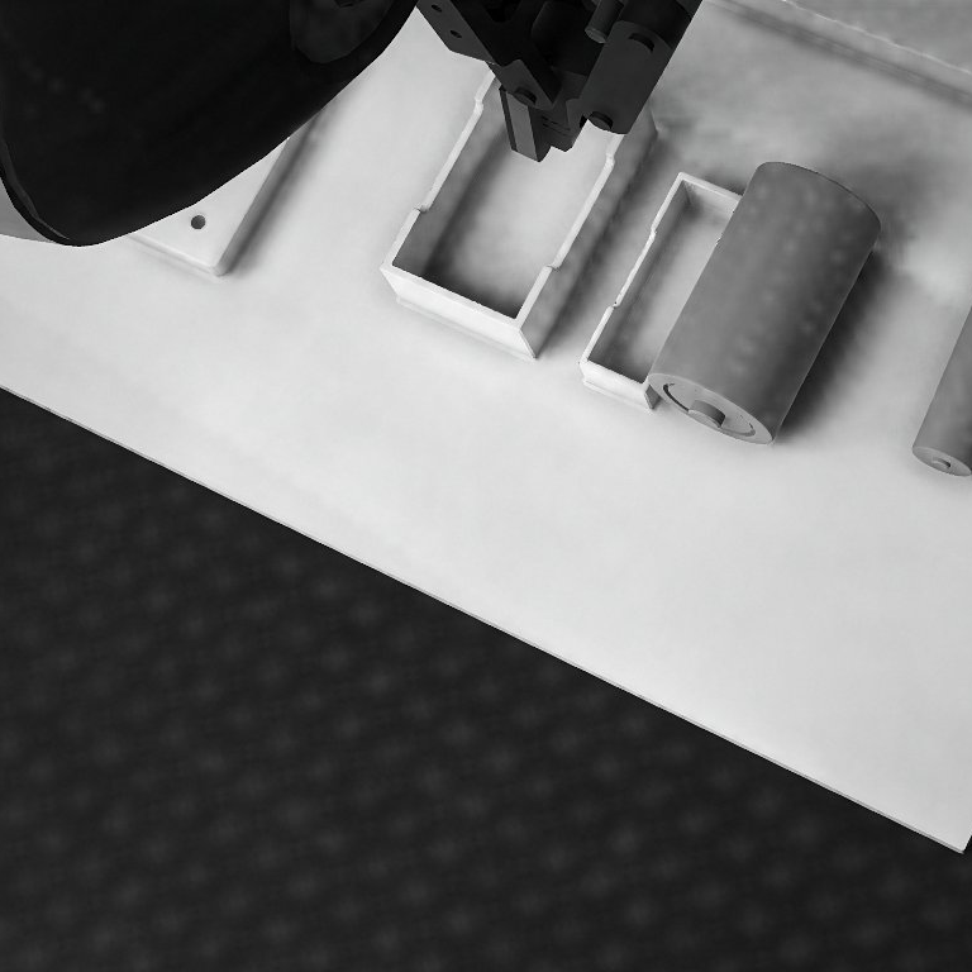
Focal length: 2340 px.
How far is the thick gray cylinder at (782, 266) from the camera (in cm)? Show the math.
True size ≈ 6.3 cm
Edge pixels: (702, 423), (828, 178)
Size in the image = √((828 - 702)² + (423 - 178)²) = 276 px
Distance from the camera = focal length · true size / size in the image = 2340 · 6.3 / 276 = 53.4 cm
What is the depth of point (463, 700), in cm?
55.2
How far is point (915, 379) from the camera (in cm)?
55.0
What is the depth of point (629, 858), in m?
0.54
